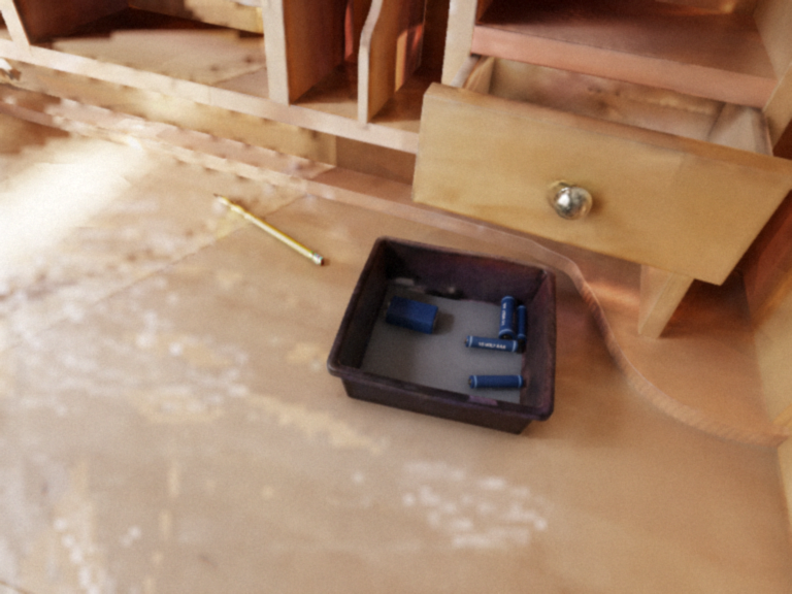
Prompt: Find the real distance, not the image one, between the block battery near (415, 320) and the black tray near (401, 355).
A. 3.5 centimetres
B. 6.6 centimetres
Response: A

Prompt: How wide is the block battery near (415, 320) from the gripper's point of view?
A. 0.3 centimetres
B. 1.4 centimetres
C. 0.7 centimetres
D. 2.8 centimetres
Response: D

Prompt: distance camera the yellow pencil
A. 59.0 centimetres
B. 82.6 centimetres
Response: A

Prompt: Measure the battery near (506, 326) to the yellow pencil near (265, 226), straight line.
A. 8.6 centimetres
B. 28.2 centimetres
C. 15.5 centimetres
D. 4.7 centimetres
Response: B

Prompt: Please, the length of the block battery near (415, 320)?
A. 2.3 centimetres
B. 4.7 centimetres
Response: B

